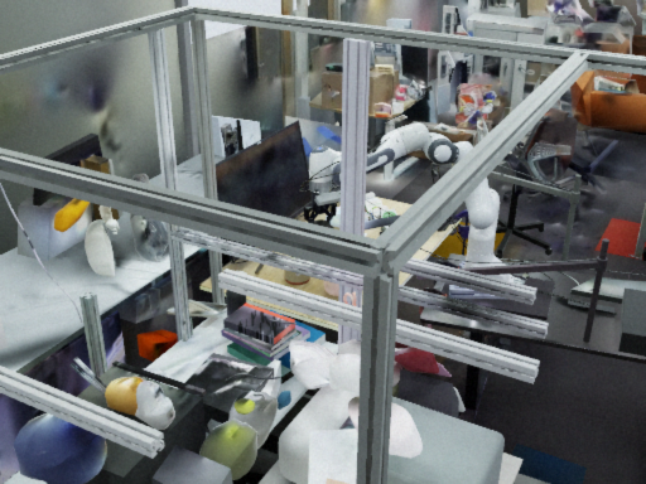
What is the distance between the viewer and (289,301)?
2091 mm

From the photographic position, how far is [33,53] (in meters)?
2.06

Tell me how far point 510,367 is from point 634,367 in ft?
8.40

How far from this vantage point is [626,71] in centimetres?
204.0

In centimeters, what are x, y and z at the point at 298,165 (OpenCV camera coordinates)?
(-12.0, -37.2, 376.1)

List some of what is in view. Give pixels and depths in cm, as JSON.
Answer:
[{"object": "white bag", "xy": [105, 260], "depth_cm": 317.1}, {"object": "red-spined book", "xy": [256, 329], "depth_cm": 279.4}]

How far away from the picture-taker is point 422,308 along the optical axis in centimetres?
335.1

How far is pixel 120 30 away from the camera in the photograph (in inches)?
91.92

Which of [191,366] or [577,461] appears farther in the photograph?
[577,461]

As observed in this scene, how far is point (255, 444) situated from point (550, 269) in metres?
1.26

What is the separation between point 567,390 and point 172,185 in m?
2.31

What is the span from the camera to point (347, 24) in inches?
93.81

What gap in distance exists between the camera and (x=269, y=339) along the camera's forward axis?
2759 millimetres

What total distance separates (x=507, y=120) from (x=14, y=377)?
1.18 m

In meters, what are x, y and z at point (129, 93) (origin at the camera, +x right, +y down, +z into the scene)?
(-1.126, -0.862, 4.491)

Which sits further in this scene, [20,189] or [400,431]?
[20,189]

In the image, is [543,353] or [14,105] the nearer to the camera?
[14,105]

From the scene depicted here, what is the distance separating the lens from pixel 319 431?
95.49 inches
